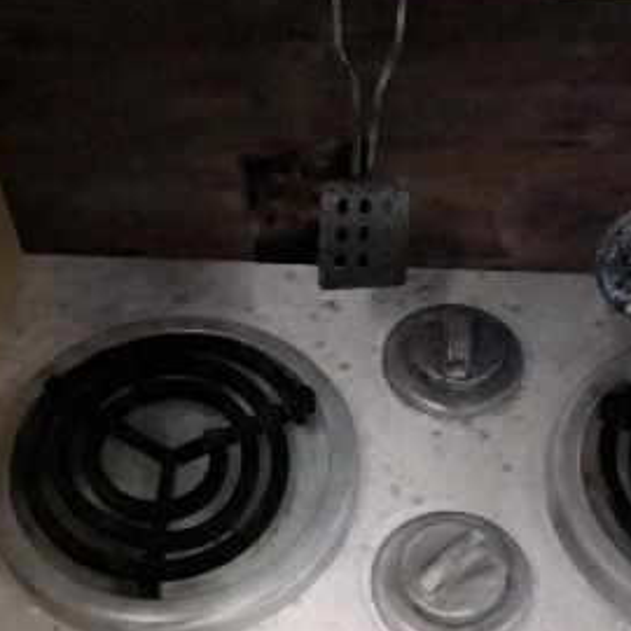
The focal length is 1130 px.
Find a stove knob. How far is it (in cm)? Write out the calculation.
Pixel: (468, 569)
Edge pixels: (397, 573), (506, 573)
Apparent size = 506 − 397 = 109 px
Real size ≈ 3.6 cm
Distance from the camera = focal length × real size / apparent size = 1130 × 3.6 / 109 = 37.3 cm
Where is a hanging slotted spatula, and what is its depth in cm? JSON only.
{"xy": [379, 246], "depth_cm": 37.1}
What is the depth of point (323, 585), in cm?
38.6
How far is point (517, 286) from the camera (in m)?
0.461
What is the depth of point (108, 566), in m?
0.369
